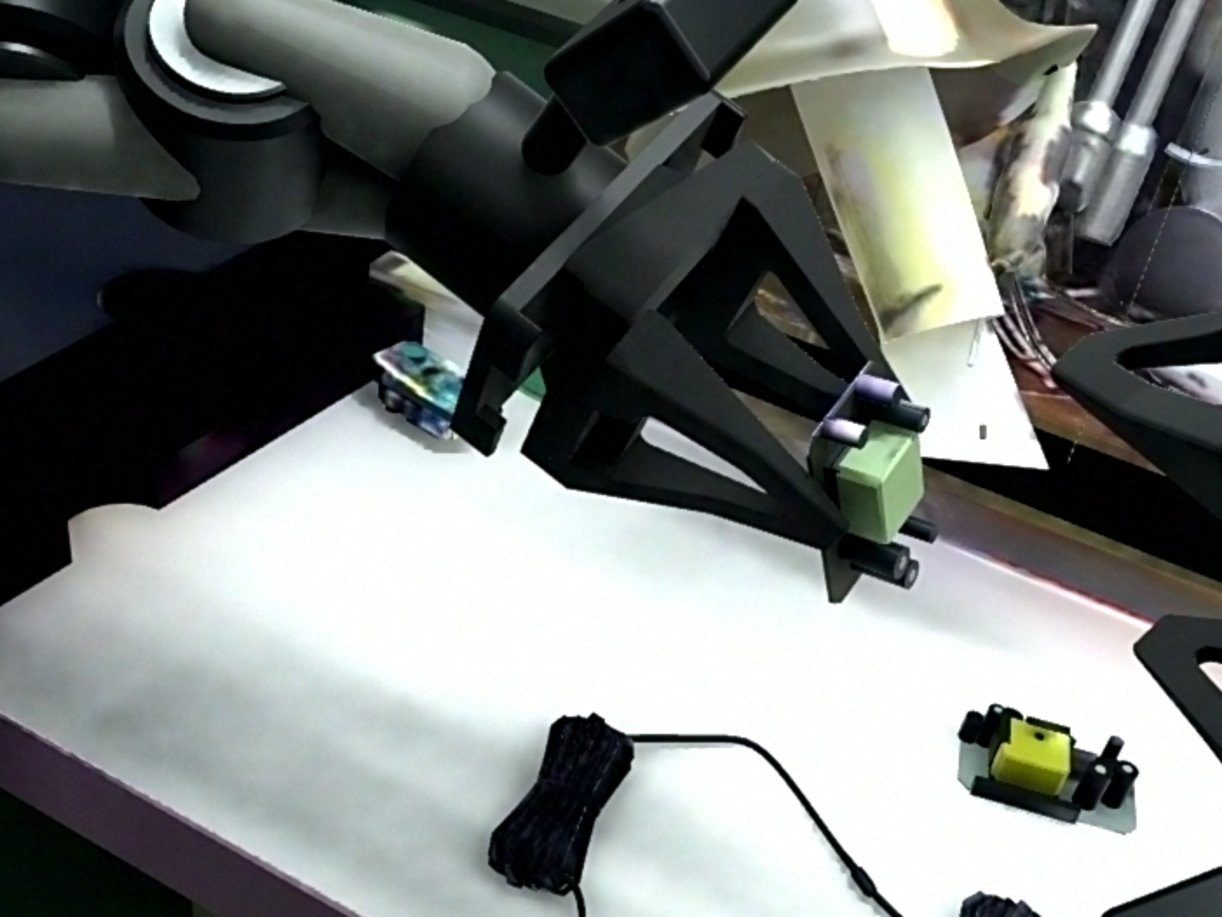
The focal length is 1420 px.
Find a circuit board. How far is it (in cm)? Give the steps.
Position in the image: (1039, 778)
Edges: (960, 743), (1134, 790)
Span in the image = sqrt((1134 - 960)**2 + (790 - 743)**2) = 180 px
Actual span ~ 6.3 cm
Distance from the camera = focal length * actual span / span in the image = 1420 * 6.3 / 180 = 49.7 cm
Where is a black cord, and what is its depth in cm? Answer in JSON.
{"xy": [576, 748], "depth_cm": 49.5}
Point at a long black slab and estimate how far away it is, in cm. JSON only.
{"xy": [145, 473], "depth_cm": 57.6}
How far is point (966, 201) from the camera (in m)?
0.51
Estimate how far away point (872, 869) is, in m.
0.48
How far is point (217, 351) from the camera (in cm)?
58.9
